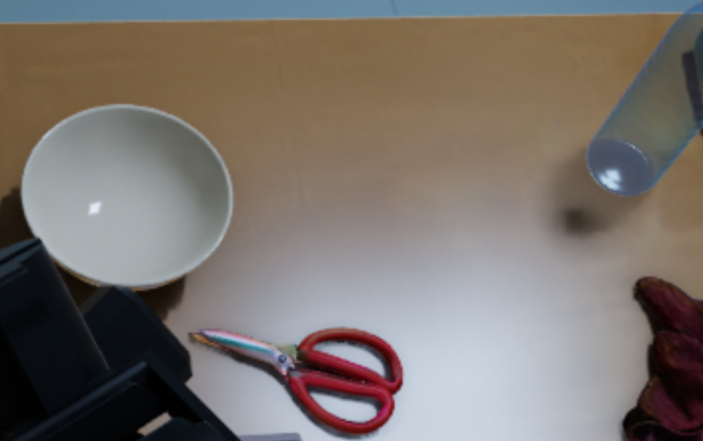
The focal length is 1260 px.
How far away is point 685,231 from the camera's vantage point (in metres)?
1.027

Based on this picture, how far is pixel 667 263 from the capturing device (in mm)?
1007

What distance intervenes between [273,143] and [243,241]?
92 mm

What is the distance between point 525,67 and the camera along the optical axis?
107.6 cm

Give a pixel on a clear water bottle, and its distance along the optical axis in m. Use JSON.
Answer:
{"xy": [657, 113], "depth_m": 0.939}

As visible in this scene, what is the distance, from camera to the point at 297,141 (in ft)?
3.240

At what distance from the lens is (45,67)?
970mm

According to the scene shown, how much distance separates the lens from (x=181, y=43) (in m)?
1.010

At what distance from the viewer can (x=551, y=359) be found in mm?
940

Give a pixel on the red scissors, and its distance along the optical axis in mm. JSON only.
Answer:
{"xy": [375, 387], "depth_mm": 884}

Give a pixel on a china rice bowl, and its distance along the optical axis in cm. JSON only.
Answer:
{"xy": [111, 167], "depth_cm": 91.5}

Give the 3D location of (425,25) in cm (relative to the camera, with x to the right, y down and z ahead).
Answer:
(6.2, -16.4, 107.5)

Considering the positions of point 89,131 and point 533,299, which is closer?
point 89,131

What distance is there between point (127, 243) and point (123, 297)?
0.303 metres

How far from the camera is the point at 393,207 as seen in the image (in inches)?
38.44

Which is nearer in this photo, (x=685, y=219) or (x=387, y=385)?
(x=387, y=385)

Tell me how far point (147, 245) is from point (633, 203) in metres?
0.396

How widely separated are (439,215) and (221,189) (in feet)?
0.610

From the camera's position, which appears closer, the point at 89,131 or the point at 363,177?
the point at 89,131

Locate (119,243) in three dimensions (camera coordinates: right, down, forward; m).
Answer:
(-0.167, 0.016, 0.899)
